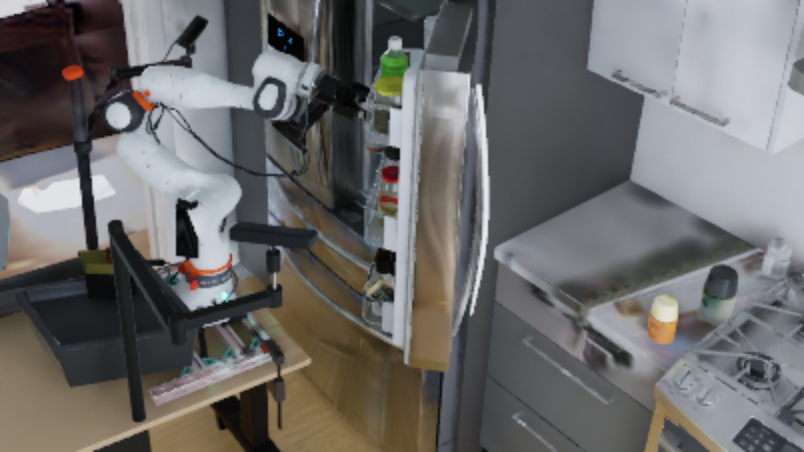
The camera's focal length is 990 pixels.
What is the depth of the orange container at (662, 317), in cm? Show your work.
True size ≈ 13.4 cm
Opposite edges: (658, 343), (667, 295)
Apparent size = √((667 - 658)² + (343 - 295)²) = 49 px
Depth = focal length × true size / apparent size = 990 × 13.4 / 49 = 270.7 cm
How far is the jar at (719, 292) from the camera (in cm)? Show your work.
True size ≈ 16.4 cm
Opposite edges: (711, 323), (726, 266)
Apparent size = √((726 - 711)² + (323 - 266)²) = 59 px
Depth = focal length × true size / apparent size = 990 × 16.4 / 59 = 275.2 cm
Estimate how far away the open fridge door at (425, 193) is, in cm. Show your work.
True size ≈ 89.6 cm
Opposite edges: (422, 367), (430, 16)
Apparent size = √((430 - 422)² + (367 - 16)²) = 351 px
Depth = focal length × true size / apparent size = 990 × 89.6 / 351 = 252.7 cm
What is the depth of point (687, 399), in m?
2.481
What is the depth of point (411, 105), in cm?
221.6
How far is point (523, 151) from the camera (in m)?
2.881
